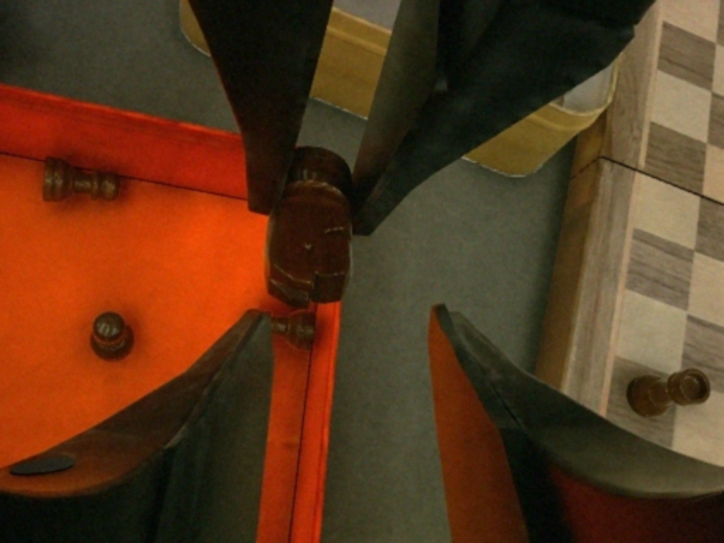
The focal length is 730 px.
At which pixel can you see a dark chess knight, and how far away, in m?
(311, 194), 0.157 m

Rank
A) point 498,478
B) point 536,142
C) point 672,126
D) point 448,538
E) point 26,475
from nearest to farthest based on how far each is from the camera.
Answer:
1. point 26,475
2. point 498,478
3. point 448,538
4. point 536,142
5. point 672,126

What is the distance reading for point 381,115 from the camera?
157mm

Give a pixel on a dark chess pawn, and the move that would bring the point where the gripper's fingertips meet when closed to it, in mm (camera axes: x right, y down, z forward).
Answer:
(301, 327), offset (-20, 15, 134)

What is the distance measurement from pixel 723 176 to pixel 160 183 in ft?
0.835

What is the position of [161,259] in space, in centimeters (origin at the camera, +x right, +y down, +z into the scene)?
(-7.8, -0.5, 28.6)

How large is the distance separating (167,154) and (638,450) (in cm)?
22.6

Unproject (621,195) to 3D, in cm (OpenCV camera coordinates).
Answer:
(11.5, -3.3, 32.3)

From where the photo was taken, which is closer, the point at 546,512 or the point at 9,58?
the point at 546,512

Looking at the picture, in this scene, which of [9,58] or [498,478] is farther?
[9,58]

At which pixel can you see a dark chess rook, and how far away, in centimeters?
[639, 392], 28.8 centimeters

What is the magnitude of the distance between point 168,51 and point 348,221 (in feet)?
0.656

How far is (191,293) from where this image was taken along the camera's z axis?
0.935 ft

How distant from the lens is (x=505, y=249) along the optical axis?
0.332m

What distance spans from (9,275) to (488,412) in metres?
0.230

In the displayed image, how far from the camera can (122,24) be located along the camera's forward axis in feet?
1.035

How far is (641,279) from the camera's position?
1.027 ft

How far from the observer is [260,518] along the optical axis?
0.875 ft

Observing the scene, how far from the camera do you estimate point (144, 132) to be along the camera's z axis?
0.832 feet

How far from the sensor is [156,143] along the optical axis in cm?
26.1
